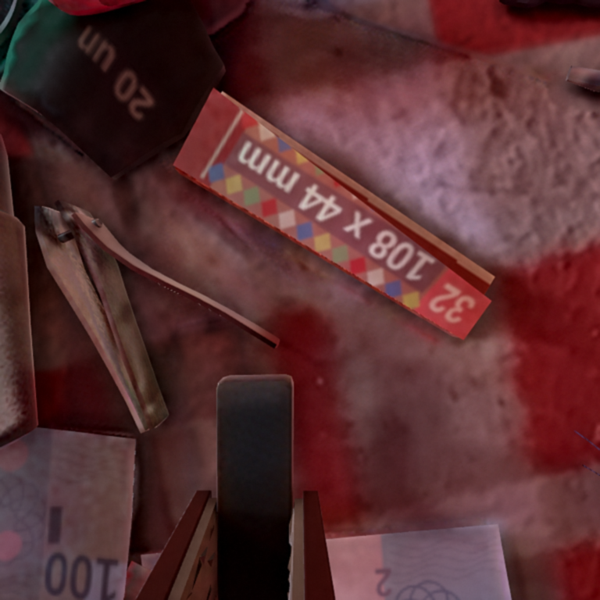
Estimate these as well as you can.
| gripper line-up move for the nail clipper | 1.4 in to the left / 1.1 in up |
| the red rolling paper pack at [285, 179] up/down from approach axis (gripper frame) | 3.6 in up |
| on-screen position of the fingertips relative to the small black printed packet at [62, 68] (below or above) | below |
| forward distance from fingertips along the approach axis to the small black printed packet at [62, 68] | 1.0 in |
